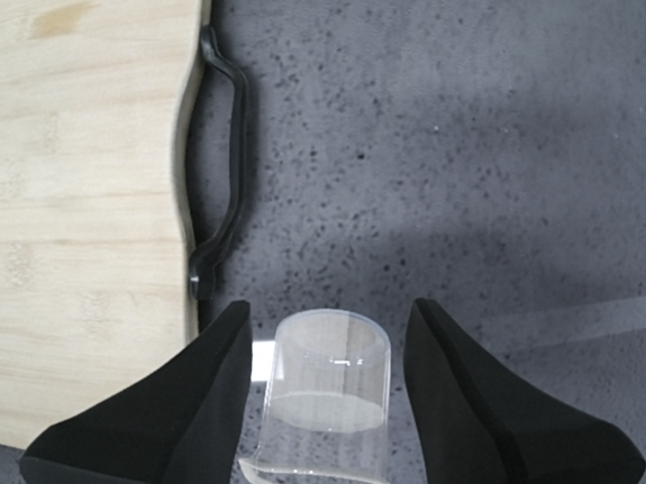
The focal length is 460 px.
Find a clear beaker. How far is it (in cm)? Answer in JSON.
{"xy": [323, 387], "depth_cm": 14.0}
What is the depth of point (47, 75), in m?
0.175
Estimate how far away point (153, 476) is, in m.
0.051
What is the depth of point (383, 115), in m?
0.197
